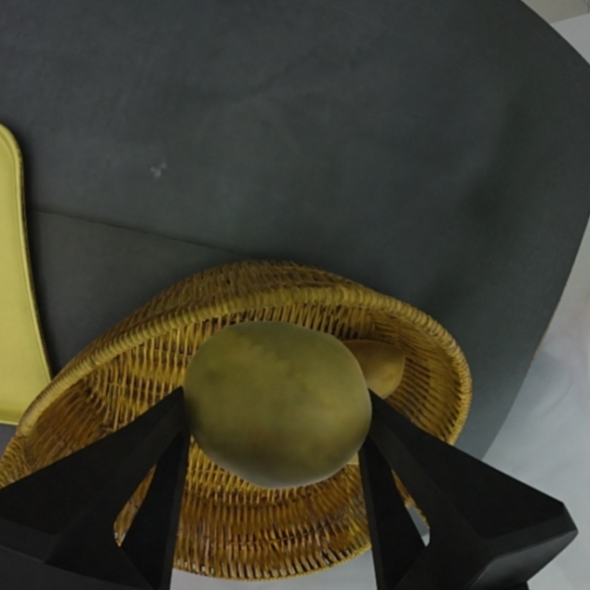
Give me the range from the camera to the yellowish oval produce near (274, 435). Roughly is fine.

3in

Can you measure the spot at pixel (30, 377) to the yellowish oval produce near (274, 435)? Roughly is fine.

9in

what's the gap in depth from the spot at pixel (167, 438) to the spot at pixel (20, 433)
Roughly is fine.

2in

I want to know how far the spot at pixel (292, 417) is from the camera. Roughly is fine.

3in

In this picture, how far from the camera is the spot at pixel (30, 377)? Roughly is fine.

9in

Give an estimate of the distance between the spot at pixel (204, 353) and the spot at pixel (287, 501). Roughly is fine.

10in

